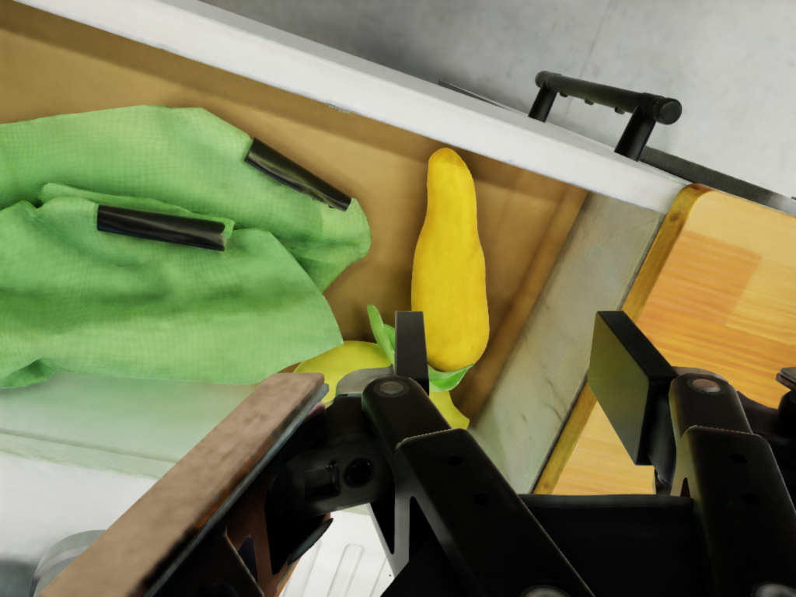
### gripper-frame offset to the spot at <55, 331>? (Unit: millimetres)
left: 158 mm, down: 30 mm, forward: 71 mm

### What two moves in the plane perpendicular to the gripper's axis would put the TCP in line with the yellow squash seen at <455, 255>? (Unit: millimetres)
left: 3 mm, down: 13 mm

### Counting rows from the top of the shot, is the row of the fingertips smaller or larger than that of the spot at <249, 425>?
smaller

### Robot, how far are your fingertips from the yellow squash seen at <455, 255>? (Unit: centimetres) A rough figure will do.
approx. 11 cm

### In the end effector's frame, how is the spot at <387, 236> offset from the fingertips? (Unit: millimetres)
left: 32 mm, down: 13 mm, forward: 138 mm

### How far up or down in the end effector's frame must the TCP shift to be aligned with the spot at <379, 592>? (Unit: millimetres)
down: 148 mm

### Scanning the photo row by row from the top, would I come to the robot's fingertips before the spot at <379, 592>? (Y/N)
Y

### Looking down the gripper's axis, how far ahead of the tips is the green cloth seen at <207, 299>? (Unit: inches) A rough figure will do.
approx. 4 in

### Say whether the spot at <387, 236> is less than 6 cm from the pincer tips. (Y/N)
N

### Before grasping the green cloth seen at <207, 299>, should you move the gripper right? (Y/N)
N

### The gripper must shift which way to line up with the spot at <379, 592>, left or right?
left

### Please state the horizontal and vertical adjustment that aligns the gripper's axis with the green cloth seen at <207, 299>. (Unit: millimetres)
left: 107 mm, down: 29 mm

